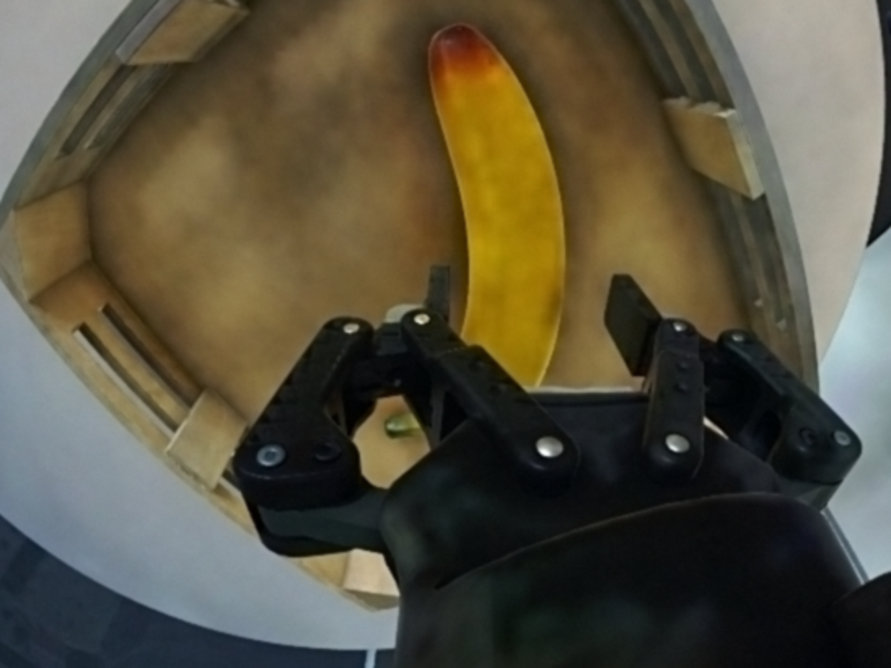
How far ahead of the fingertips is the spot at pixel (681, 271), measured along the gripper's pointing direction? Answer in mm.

~17 mm

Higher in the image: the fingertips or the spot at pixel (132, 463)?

The fingertips

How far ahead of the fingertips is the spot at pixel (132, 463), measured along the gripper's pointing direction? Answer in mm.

~22 mm

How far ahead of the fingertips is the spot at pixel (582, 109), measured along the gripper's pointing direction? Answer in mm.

~17 mm

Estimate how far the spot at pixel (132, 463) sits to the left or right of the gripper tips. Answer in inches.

Left 10.1 in

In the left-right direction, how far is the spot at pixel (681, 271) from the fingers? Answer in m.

Right 0.074 m

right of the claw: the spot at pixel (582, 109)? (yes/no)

Yes

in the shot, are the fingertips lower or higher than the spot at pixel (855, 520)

Higher

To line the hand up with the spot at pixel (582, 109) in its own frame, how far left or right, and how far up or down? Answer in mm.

Right 19 mm and up 66 mm

